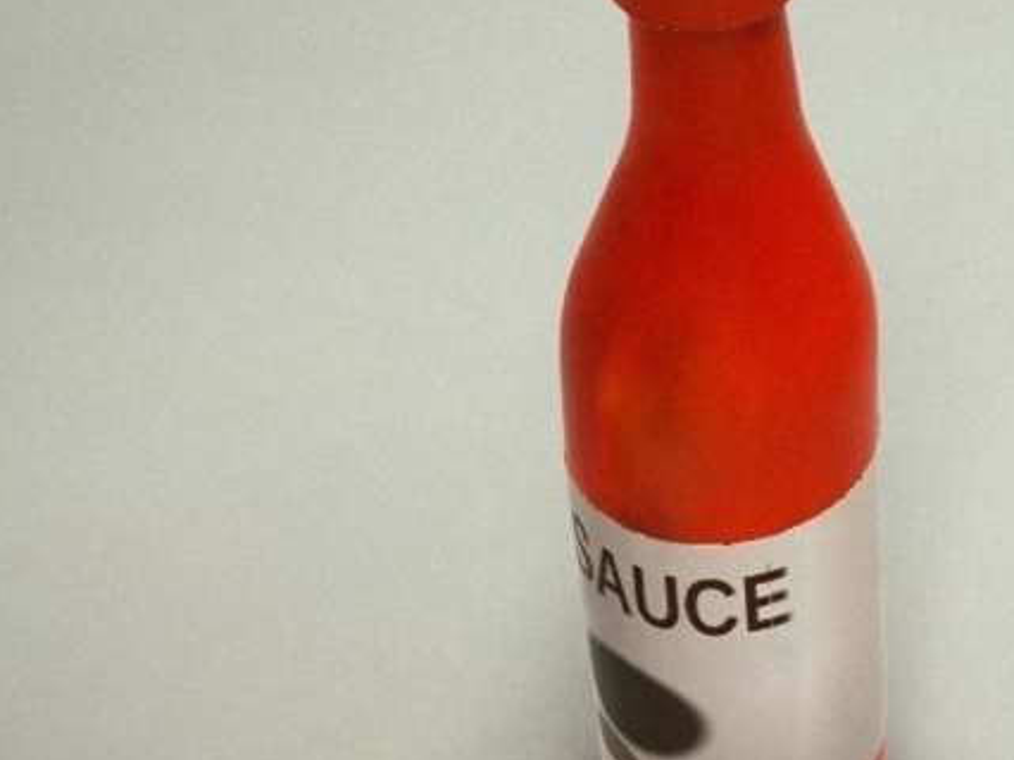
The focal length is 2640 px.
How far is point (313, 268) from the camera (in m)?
0.373
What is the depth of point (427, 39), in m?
0.422
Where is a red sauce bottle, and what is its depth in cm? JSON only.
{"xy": [720, 665], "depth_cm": 25.3}
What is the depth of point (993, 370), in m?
0.354
